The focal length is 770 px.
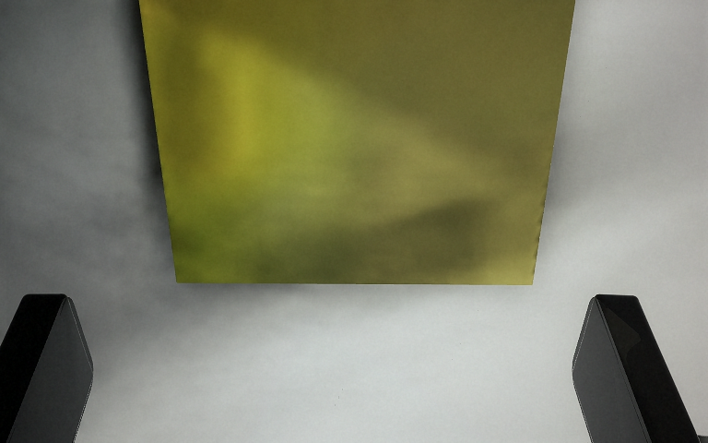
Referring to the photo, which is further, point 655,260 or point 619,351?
point 655,260

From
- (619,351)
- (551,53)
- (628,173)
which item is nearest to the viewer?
(619,351)

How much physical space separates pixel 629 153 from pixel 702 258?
3.4 centimetres

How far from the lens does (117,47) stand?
0.15 m

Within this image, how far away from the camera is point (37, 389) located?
0.11m

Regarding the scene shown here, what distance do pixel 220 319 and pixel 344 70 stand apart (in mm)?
75

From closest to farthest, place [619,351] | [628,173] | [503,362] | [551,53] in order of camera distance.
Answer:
1. [619,351]
2. [551,53]
3. [628,173]
4. [503,362]

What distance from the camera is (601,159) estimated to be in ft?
0.54

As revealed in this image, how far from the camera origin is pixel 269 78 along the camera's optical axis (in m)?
0.14

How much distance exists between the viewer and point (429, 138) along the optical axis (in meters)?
0.15

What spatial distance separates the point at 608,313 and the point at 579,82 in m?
0.06

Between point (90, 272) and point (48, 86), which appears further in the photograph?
point (90, 272)

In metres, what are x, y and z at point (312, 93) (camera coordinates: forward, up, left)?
(0.142, 0.024, 0.008)

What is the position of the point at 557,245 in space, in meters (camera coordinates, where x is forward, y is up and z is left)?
(0.175, -0.006, -0.046)

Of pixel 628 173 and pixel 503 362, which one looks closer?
pixel 628 173

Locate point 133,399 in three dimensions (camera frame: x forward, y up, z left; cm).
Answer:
(19.9, -4.6, 5.7)

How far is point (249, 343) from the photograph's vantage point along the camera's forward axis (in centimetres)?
18.9

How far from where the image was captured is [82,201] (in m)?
0.17

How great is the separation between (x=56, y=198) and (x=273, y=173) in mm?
53

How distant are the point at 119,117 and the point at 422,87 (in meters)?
0.06

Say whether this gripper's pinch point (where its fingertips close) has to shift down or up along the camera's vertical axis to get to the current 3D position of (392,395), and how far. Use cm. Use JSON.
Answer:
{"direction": "down", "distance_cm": 3.5}

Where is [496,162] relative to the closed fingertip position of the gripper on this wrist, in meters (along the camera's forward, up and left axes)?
(0.006, 0.022, -0.031)

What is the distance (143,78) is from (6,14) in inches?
1.10

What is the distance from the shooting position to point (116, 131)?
0.16 metres

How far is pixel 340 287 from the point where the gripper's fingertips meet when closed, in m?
0.04

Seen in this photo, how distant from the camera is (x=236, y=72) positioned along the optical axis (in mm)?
140

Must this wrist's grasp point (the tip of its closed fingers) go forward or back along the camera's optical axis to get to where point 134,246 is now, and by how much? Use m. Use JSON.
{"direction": "forward", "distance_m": 0.032}
